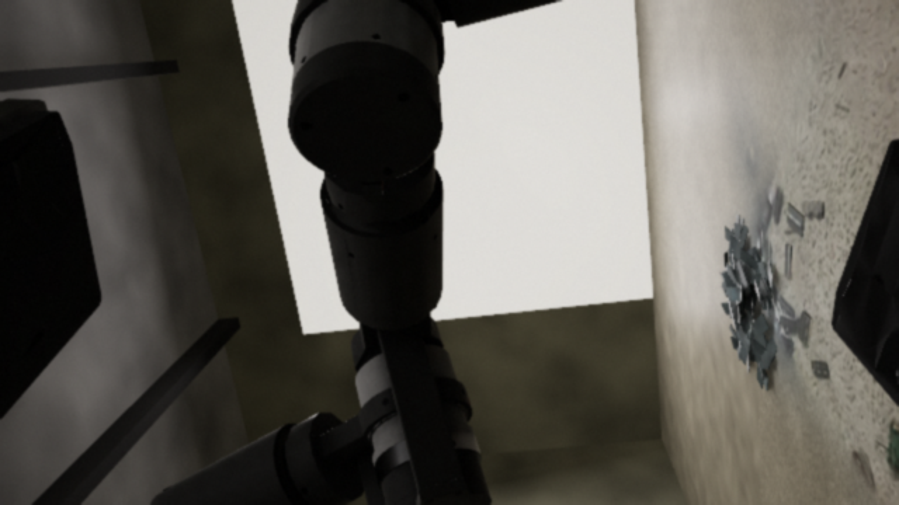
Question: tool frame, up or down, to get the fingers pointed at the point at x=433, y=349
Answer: Down.

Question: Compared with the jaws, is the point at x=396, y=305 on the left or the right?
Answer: Left.

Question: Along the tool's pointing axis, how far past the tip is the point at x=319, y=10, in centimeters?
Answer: ~22.1 centimeters.

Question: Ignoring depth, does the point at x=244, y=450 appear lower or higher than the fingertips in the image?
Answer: Lower.

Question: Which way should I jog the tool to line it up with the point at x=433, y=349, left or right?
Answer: Left.

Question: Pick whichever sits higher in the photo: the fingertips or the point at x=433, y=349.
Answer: The fingertips.

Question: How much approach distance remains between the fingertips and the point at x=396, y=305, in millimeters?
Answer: ~281 millimeters.

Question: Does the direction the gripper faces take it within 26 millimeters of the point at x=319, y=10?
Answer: No.

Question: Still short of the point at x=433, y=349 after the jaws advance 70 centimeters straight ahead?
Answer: No.

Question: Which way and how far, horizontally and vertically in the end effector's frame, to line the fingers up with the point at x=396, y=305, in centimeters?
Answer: 3.7 centimeters left, then 18.3 centimeters down.

